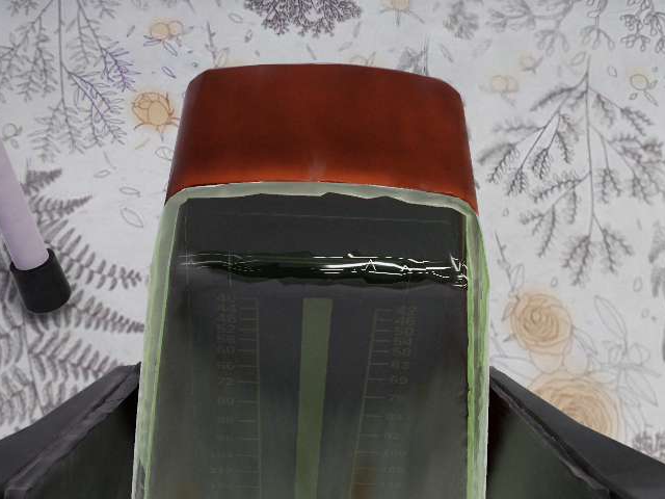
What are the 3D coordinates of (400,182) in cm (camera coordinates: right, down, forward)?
(0.8, -0.8, 9.3)

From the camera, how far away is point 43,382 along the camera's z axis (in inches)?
12.17

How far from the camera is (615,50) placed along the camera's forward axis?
39.2cm

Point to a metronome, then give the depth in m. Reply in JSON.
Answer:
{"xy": [220, 147], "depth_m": 0.096}

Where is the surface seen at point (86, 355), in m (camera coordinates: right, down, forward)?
(-0.100, 0.043, 0.314)

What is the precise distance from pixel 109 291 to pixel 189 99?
236 millimetres

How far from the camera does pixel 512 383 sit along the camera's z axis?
0.134 metres

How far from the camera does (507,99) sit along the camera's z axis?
0.376 metres

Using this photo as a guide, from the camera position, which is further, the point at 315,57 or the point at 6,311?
the point at 315,57

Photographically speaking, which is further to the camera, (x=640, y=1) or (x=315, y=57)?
(x=640, y=1)

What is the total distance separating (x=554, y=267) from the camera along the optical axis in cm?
34.4

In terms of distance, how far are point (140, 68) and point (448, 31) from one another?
0.499 feet

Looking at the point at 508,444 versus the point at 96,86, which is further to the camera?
the point at 96,86

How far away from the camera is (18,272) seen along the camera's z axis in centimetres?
29.8

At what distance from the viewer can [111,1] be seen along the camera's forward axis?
0.382 meters

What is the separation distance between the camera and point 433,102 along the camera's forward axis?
0.341 feet

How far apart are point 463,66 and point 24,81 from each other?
0.690ft

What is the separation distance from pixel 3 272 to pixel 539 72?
0.266 metres
